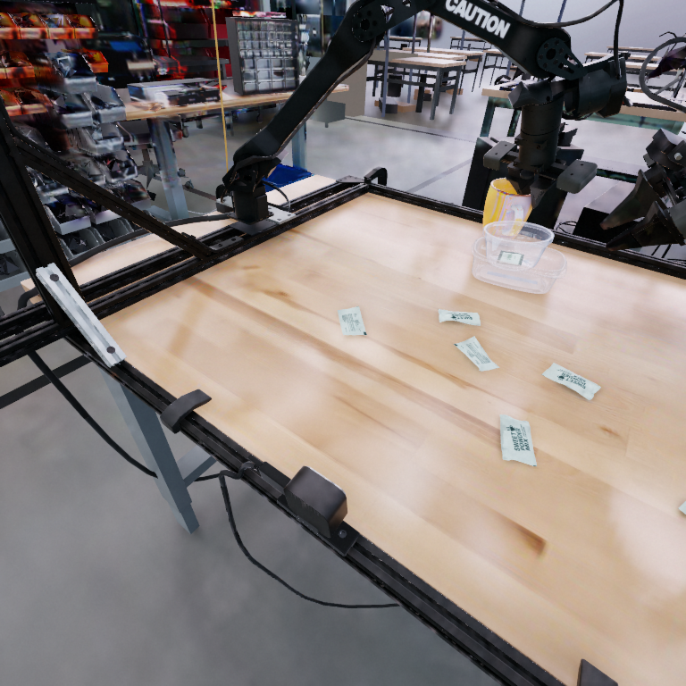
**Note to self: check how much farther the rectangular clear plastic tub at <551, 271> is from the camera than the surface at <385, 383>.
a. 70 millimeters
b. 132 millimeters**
b

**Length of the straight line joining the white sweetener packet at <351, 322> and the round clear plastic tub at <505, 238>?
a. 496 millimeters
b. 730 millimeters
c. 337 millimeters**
c

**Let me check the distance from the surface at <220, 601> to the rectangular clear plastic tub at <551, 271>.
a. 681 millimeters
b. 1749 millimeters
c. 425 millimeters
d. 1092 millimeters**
d

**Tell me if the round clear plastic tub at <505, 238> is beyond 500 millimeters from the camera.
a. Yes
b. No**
a

